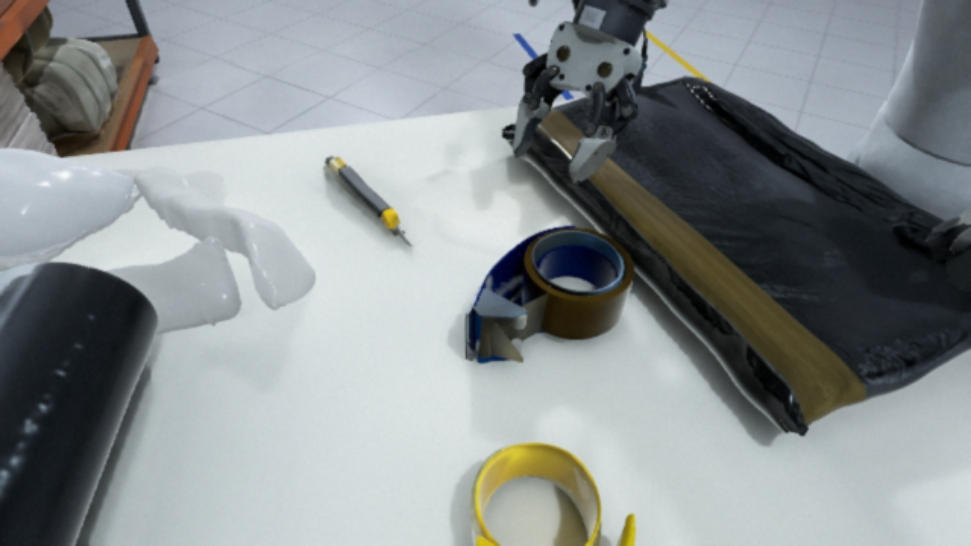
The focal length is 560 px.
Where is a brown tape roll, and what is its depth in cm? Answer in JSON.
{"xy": [603, 316], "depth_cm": 45.9}
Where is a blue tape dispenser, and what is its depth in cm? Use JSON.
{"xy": [502, 342], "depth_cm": 43.9}
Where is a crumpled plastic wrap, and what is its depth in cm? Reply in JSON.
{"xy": [46, 205], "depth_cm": 50.6}
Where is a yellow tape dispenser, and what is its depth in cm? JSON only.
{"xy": [534, 464], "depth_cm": 37.3}
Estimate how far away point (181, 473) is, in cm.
39.0
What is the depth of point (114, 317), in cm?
38.8
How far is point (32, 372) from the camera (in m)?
0.33
